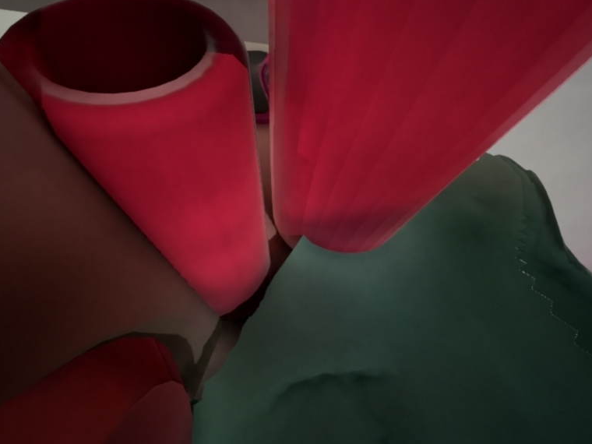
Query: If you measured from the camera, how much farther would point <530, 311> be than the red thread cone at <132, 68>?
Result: Roughly 6.8 centimeters farther from the camera.
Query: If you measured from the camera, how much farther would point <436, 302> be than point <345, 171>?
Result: Roughly 3.6 centimeters farther from the camera.
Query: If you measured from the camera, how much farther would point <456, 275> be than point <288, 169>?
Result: Roughly 3.1 centimeters farther from the camera.
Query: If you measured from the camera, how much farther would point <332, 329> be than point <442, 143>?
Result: Roughly 3.5 centimeters farther from the camera.
